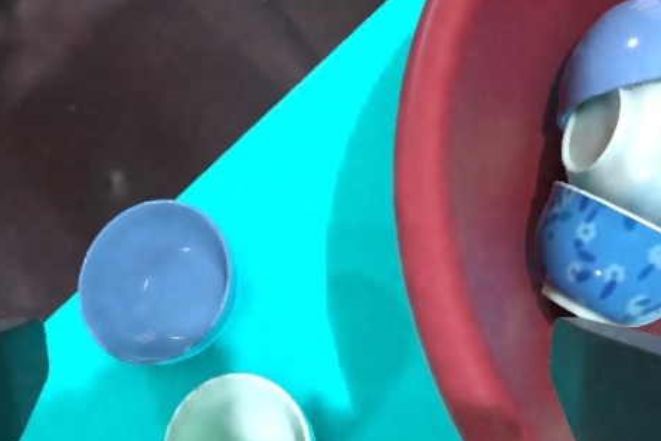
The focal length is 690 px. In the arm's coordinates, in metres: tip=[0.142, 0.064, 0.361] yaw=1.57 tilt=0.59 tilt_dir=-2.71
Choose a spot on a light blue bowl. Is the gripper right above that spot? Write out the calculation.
Light blue bowl: at (614, 62)
Going straight down, the gripper lands at: (448, 421)
Gap right in the image ≈ 0.087 m
Gap up in the image ≈ 0.147 m
Image right, in the arm's axes = (cos(yaw), sin(yaw)) = (cos(1.57), sin(1.57)) = (0.001, 1.000)
Image up, in the arm's axes = (-sin(yaw), cos(yaw)) = (-1.000, 0.001)
Move = gap right * image right + gap up * image up = 0.087 * (0.001, 1.000) + 0.147 * (-1.000, 0.001) = (-0.147, 0.087) m
New position = tip + move = (0.142, 0.064) + (-0.147, 0.087) = (-0.005, 0.151) m
Length of the move = sqrt((-0.147)^2 + 0.087^2) = 0.171 m
Lined up (within 0.02 m)? 0.171 >= 0.02, so no
